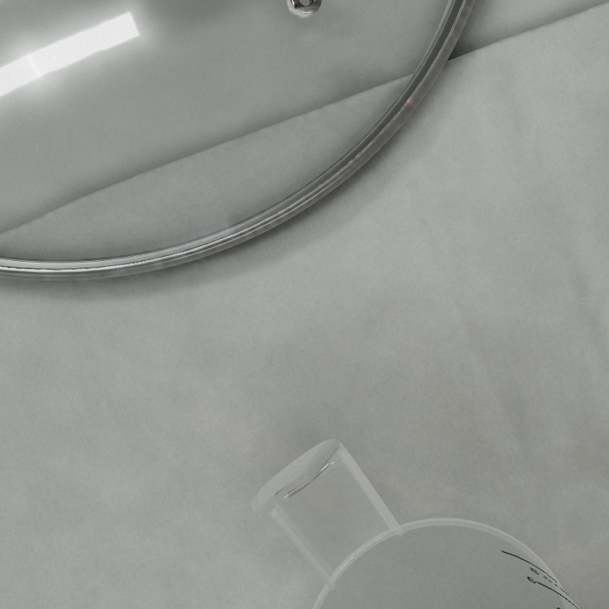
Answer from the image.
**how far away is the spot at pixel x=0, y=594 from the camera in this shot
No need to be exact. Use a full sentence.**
The distance between the camera and the spot at pixel x=0, y=594 comes out to 8in.

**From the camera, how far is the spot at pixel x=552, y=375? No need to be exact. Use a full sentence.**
The camera is separated from the spot at pixel x=552, y=375 by 9in.

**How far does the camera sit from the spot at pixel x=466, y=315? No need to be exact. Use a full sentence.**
The spot at pixel x=466, y=315 lies at roughly 8in from the camera.

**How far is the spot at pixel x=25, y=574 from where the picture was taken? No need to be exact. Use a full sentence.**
Measured from the camera, the spot at pixel x=25, y=574 is 8in away.

